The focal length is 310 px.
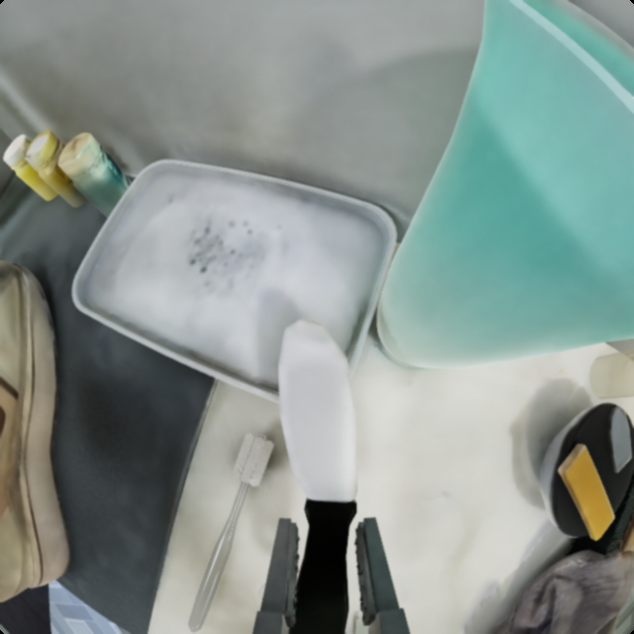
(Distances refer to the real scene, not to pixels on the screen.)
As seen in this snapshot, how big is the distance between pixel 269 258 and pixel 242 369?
0.07 m

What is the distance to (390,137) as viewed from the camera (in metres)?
0.12

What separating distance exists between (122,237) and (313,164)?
129 mm

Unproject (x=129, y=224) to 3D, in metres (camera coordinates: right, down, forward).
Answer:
(-0.123, -0.061, 0.169)

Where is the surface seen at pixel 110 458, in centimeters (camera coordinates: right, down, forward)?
(-14.3, 9.7, 16.3)

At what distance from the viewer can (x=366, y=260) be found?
6.39 inches

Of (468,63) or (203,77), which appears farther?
(203,77)

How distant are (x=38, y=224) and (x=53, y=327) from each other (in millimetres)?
126

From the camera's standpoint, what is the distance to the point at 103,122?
160 millimetres

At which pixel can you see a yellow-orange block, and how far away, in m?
(595, 522), 0.110 m

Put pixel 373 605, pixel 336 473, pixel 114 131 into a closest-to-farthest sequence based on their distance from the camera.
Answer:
pixel 373 605, pixel 336 473, pixel 114 131

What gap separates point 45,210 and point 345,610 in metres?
0.39

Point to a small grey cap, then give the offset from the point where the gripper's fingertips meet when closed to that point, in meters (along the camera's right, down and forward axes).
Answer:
(619, 436), offset (0.205, 0.000, 0.029)

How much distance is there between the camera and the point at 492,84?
0.100 ft

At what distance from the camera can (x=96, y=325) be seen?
0.18 meters

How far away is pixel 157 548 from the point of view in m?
0.15

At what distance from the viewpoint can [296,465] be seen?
0.10m

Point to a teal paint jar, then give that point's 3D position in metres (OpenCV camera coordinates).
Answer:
(101, 182), at (-0.151, -0.094, 0.163)

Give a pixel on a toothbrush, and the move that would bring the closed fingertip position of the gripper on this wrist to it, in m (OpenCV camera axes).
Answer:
(221, 551), offset (-0.063, 0.064, 0.048)

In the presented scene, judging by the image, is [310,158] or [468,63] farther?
[310,158]

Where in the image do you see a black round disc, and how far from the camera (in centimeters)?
[588, 433], 13.1 centimeters

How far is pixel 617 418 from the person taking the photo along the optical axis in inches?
5.09
